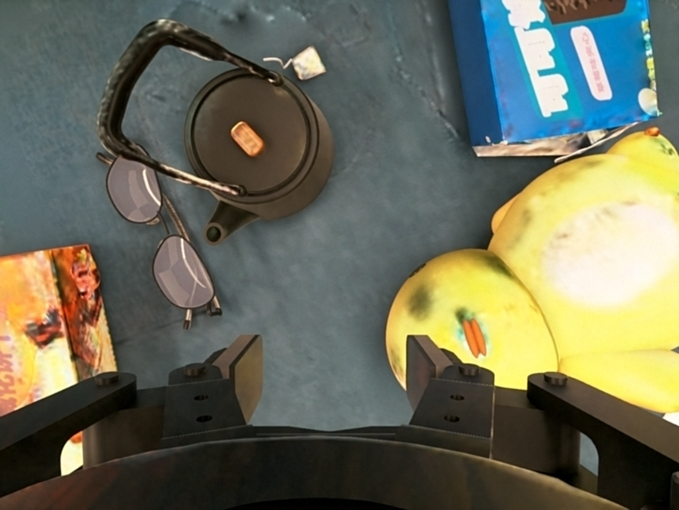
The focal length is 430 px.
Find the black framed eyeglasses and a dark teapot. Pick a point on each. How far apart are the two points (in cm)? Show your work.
Black framed eyeglasses: pixel (136, 201), depth ≈ 28.9 cm
Dark teapot: pixel (246, 205), depth ≈ 25.7 cm
Gap across the image ≈ 8.2 cm
Depth gap = 28.9 − 25.7 = 3.2 cm
Distance = √(gap across the image² + depth gap²) = √(8.2² + 3.2²) = 8.8 cm
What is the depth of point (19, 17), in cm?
29.7
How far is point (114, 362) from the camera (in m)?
0.308
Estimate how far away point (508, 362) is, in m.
0.213
